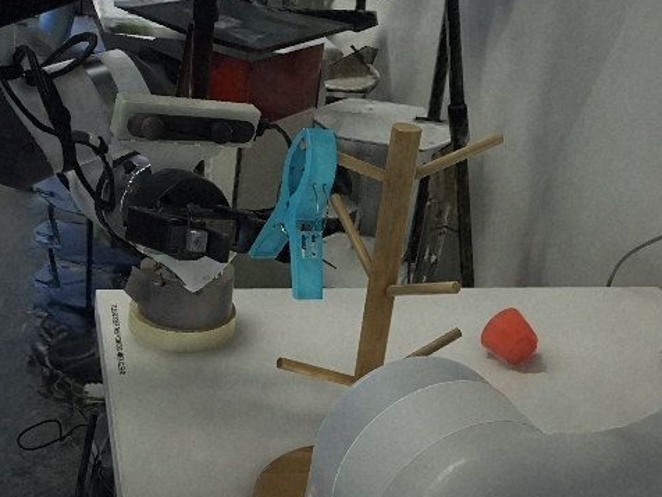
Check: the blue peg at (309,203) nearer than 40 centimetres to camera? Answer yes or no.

no

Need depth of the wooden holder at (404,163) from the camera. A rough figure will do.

79 centimetres

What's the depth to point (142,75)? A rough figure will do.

99 centimetres

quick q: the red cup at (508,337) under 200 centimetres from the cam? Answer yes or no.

yes

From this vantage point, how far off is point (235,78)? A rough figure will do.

179 centimetres

